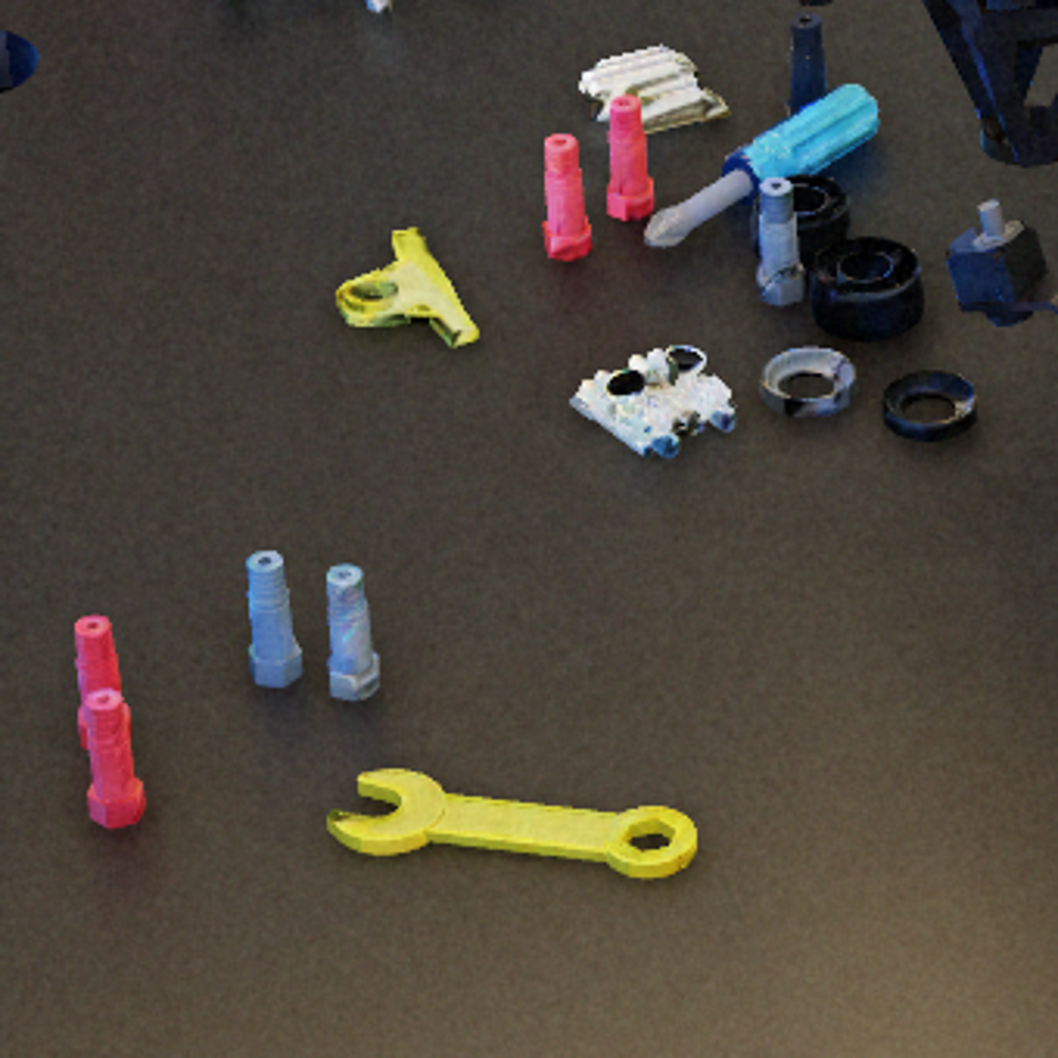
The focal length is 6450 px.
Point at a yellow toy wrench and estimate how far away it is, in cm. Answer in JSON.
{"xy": [555, 826], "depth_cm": 238.0}
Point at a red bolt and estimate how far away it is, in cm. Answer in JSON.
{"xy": [104, 717], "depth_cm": 236.4}
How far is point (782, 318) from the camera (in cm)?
266.8
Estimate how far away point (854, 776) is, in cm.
241.2
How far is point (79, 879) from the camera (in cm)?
236.4
